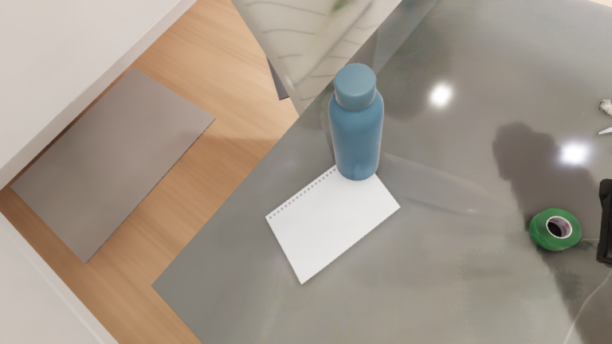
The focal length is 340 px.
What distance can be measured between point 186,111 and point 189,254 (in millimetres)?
1290

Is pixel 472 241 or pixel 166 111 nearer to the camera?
pixel 472 241

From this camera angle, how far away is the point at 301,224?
0.530 meters

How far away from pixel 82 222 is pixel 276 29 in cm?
138.8

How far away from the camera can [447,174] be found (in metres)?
0.529

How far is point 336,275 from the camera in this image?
492mm

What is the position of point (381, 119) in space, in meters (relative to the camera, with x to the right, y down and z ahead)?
(0.091, -0.063, 0.409)

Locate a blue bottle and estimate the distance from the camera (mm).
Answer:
(358,136), 412 mm

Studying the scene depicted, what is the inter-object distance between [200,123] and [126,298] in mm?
821

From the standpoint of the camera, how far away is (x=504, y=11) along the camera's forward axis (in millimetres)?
643

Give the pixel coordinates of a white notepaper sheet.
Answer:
[345, 214]

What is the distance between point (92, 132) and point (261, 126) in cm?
89.3

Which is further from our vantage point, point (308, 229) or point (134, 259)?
point (134, 259)

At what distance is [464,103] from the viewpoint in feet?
1.891

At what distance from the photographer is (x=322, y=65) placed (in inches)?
28.80

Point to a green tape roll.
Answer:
(575, 230)

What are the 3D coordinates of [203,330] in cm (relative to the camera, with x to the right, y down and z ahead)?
(-14.9, 23.0, 48.9)

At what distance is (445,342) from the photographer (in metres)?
0.439

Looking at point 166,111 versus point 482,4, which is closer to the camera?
point 482,4

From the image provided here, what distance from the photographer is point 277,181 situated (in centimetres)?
56.8
